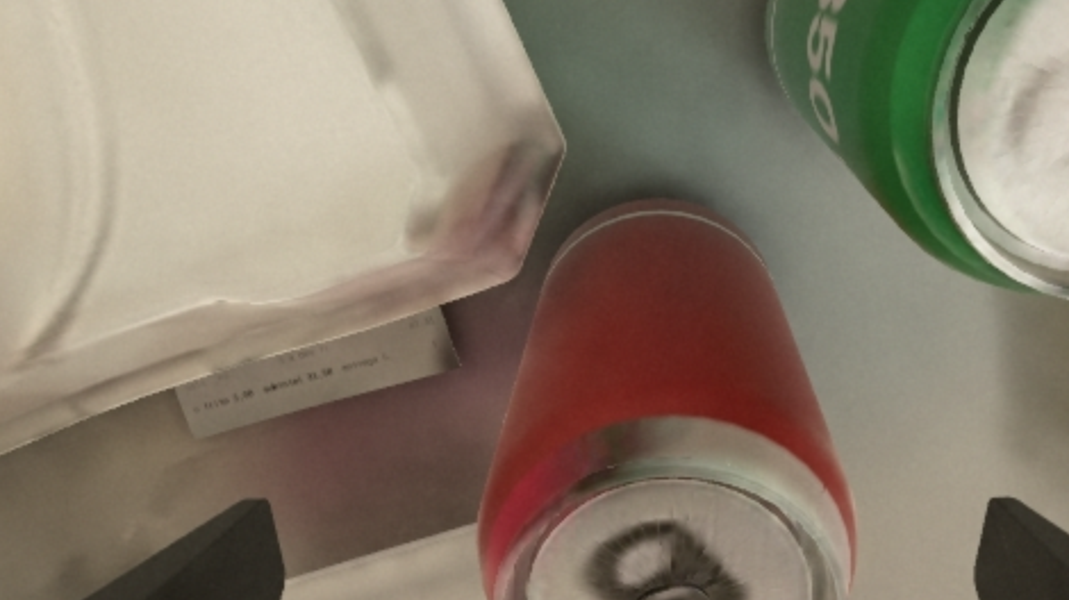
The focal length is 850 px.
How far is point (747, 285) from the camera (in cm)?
18.7
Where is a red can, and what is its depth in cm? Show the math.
Pixel: (610, 573)
Edges: (496, 451), (854, 508)
Apparent span = √((854 − 496)² + (508 − 451)²) = 363 px
Physical span ≈ 6.0 cm
Distance = focal length × physical span ÷ apparent span = 850 × 6.0 ÷ 363 = 14.0 cm
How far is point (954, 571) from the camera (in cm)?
27.8
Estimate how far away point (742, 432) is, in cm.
13.1
